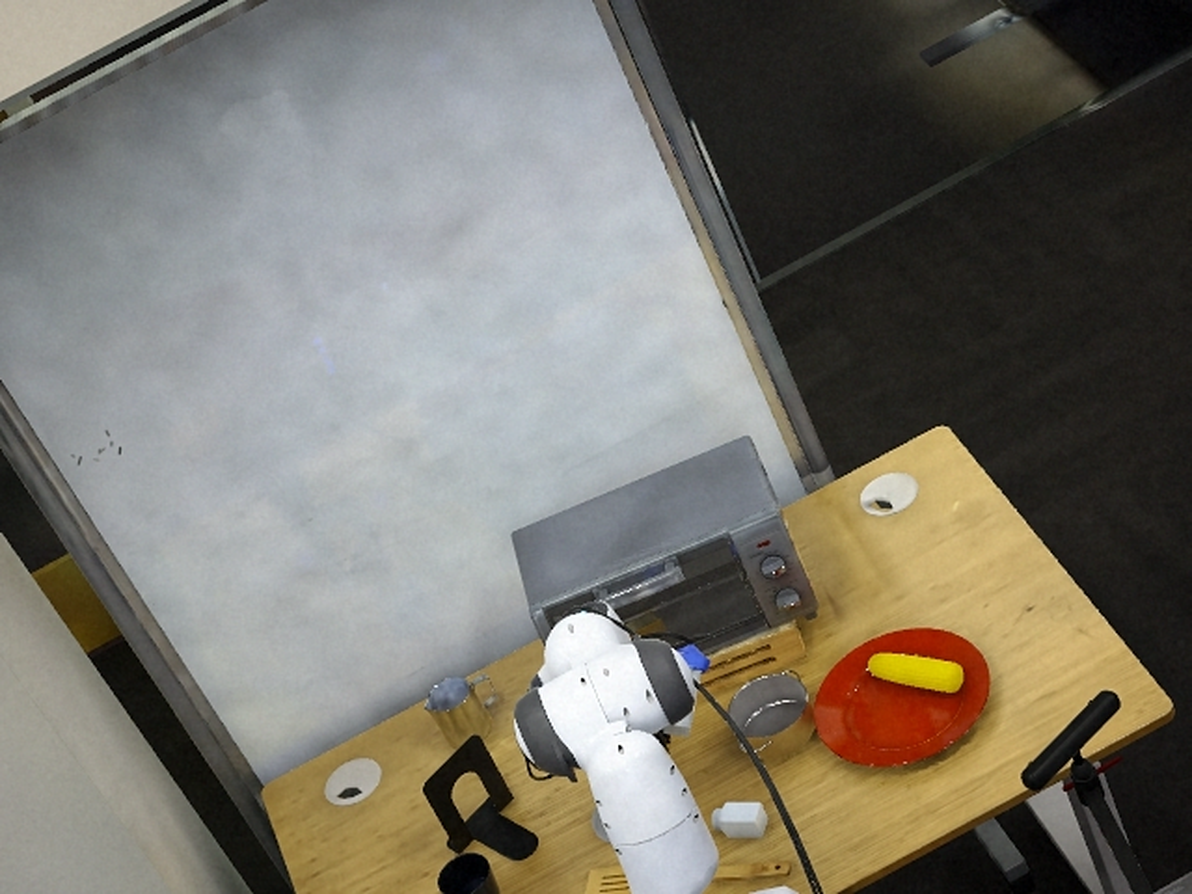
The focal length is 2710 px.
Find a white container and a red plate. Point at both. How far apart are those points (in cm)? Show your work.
White container: pixel (745, 816), depth ≈ 373.6 cm
Red plate: pixel (887, 723), depth ≈ 381.7 cm
Offset in the image plane ≈ 23.7 cm
Depth offset = 381.7 − 373.6 = 8.1 cm
Straight-line distance = √(offset in the image plane² + depth offset²) = √(23.7² + 8.1²) = 25.0 cm
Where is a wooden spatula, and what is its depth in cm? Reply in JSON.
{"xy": [757, 870], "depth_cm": 369.5}
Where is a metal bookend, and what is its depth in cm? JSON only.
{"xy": [498, 826], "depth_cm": 394.5}
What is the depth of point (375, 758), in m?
4.15
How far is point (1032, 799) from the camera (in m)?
4.67
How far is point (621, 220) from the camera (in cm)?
395.7
